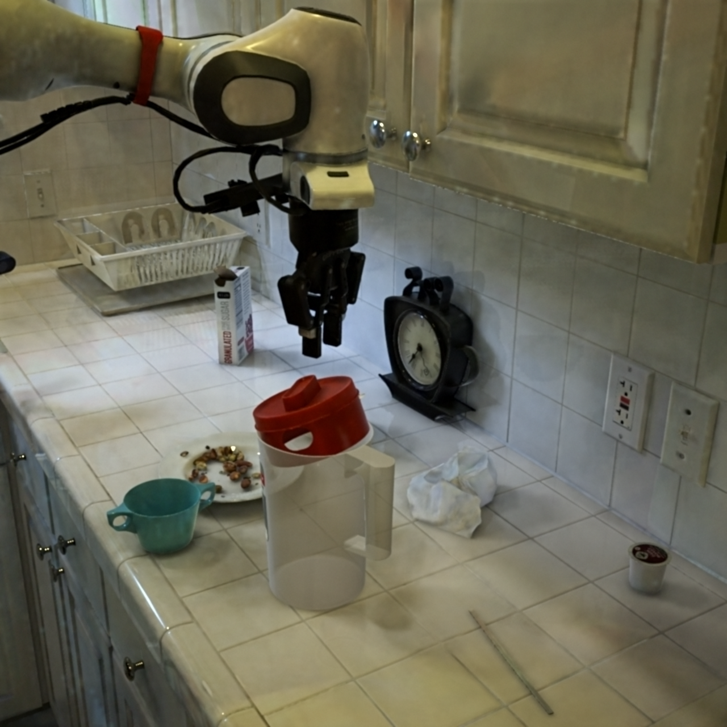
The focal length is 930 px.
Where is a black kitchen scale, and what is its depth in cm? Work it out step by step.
Location: (427, 388)
Endpoints: (425, 416), (436, 276)
Apparent span = sqrt((436 - 425)**2 + (416 - 276)**2) = 140 px
Real span ~ 23.8 cm
Depth = focal length * real span / apparent span = 930 * 23.8 / 140 = 158.1 cm
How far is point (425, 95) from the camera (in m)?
0.952
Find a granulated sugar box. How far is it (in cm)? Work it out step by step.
Location: (238, 323)
Endpoints: (231, 266), (236, 365)
Apparent span = sqrt((236 - 231)**2 + (365 - 266)**2) = 99 px
Real span ~ 18.9 cm
Depth = focal length * real span / apparent span = 930 * 18.9 / 99 = 177.5 cm
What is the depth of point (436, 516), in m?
1.246
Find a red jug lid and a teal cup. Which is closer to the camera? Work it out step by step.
Red jug lid: at (283, 421), depth ~ 99.5 cm
Teal cup: at (173, 513), depth ~ 124.3 cm
Depths: 99.5 < 124.3
Closer to the camera: red jug lid
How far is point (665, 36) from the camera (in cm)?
69.4
